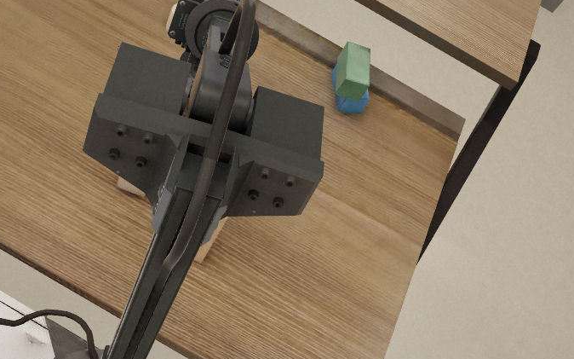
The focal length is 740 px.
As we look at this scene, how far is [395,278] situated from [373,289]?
3.2cm

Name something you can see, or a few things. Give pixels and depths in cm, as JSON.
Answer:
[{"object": "green rectangular block", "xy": [351, 69], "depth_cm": 84.9}]

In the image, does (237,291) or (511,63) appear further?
(511,63)

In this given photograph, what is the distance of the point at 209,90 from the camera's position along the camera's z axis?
13.40 inches

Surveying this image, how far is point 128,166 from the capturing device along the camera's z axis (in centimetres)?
33.4

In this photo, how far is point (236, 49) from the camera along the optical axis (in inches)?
12.25

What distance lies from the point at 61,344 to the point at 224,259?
17.3 cm

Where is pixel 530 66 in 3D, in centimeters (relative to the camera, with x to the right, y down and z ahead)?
(28.8, -13.3, 88.3)

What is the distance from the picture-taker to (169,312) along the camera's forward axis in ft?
2.238

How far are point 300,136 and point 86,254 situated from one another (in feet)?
1.313

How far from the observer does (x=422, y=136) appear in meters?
0.918

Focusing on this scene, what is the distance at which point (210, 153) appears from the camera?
0.305m

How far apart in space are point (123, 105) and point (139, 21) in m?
0.572

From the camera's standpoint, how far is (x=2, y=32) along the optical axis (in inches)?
30.78

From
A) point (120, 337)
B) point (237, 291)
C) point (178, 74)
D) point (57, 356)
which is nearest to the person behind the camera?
point (178, 74)

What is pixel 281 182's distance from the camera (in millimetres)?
334

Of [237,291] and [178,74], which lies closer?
[178,74]

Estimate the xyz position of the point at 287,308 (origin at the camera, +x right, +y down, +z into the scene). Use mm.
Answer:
(0, 125, 727)
